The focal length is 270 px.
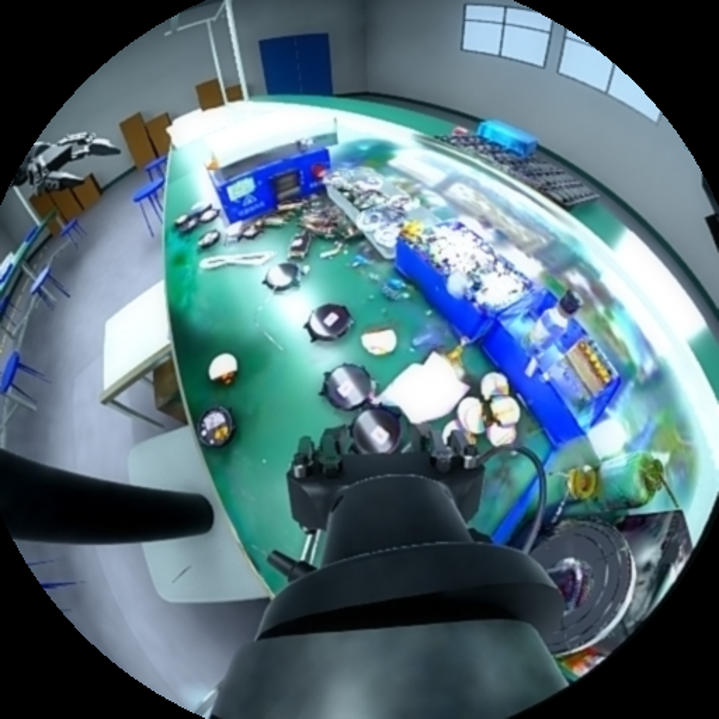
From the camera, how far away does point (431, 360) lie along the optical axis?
0.267 meters

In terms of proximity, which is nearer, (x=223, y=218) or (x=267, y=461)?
(x=267, y=461)

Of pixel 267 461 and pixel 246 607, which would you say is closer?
pixel 267 461

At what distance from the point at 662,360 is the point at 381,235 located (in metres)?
0.533

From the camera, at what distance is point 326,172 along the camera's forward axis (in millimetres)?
411

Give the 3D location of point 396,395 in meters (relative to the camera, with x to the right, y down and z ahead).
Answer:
(0.035, 0.033, 0.249)

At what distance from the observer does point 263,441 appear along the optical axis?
23.6cm

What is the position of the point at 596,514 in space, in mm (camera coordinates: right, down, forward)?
(259, 170, 177)

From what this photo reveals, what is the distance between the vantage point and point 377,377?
0.264 metres

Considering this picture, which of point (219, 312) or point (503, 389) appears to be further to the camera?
point (219, 312)

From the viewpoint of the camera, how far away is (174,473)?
642 millimetres

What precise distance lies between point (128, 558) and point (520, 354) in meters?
1.597

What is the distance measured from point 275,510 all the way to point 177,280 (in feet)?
1.204

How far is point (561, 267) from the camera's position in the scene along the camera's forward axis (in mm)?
343

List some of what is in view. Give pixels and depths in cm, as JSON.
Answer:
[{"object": "hot plate", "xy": [260, 177], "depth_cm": 35.5}, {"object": "blue parts bin", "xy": [447, 291], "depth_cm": 26.4}, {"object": "white paper sheet", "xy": [438, 388], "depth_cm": 25.2}]

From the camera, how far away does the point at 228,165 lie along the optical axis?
310mm

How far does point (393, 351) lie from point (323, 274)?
0.141 meters

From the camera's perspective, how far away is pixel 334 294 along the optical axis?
315 millimetres
